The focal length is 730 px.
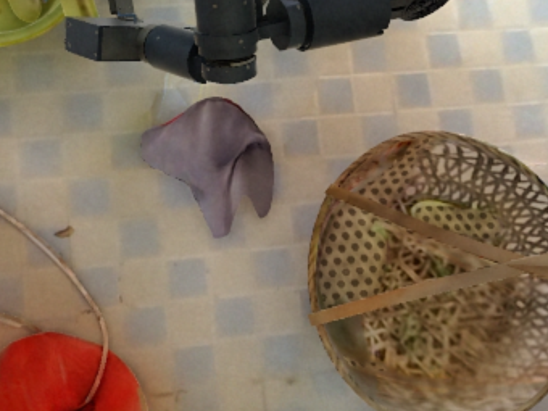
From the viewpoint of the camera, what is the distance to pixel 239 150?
122.1cm

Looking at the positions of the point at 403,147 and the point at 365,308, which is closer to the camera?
the point at 365,308

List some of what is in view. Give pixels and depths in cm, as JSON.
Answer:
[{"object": "green squash", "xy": [71, 2], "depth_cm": 98.9}, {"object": "red plastic bag", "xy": [45, 397], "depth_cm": 110.0}, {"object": "woven bamboo basket", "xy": [442, 305], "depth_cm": 127.6}]

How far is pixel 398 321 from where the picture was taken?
1.257 m

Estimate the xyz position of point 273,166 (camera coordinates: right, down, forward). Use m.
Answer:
(-0.001, -0.067, 1.257)

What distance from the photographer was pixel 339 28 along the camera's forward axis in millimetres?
822

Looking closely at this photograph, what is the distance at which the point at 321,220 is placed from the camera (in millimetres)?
1112

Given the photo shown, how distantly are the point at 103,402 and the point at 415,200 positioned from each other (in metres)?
0.626

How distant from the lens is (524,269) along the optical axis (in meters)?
0.843

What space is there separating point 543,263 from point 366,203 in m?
0.294

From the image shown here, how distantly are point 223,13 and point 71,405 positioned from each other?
701mm

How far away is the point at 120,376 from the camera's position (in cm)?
118.0

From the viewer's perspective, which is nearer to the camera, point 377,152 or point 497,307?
point 377,152

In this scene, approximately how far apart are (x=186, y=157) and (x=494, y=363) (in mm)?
647

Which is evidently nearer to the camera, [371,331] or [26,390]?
[26,390]

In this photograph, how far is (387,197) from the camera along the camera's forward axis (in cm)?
128.4

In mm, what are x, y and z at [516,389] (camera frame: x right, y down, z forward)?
(401, 304, 1210)

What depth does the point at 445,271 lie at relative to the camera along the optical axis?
128.2cm
